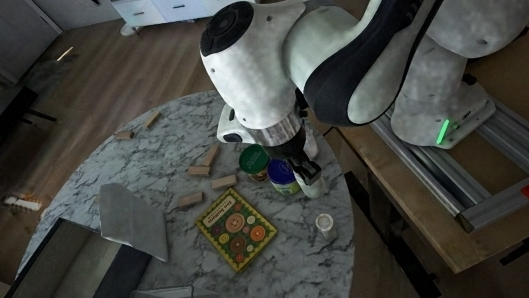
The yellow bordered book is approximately 131 millimetres in width.
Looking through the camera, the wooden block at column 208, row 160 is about 860 millimetres away.
